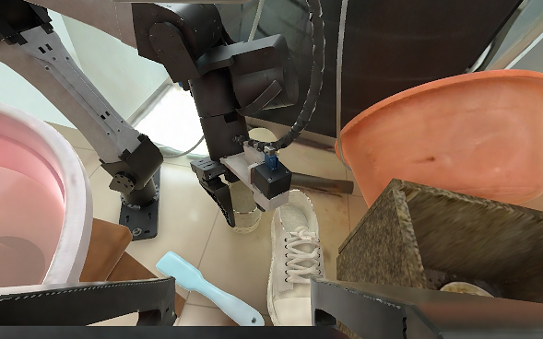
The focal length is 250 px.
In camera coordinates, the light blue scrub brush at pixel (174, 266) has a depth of 17.3 inches.
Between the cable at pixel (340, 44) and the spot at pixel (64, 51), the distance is 15.8 inches.
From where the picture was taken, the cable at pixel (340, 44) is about 15.9 inches away.
